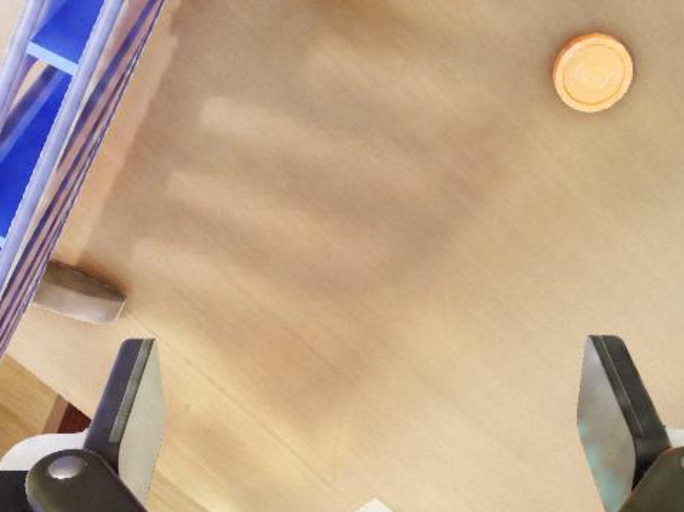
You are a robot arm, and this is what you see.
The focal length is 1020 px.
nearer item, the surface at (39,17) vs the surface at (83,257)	the surface at (39,17)
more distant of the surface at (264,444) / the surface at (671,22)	the surface at (264,444)
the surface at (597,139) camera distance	42.9 cm
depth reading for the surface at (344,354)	47.7 cm
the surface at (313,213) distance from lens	44.5 cm
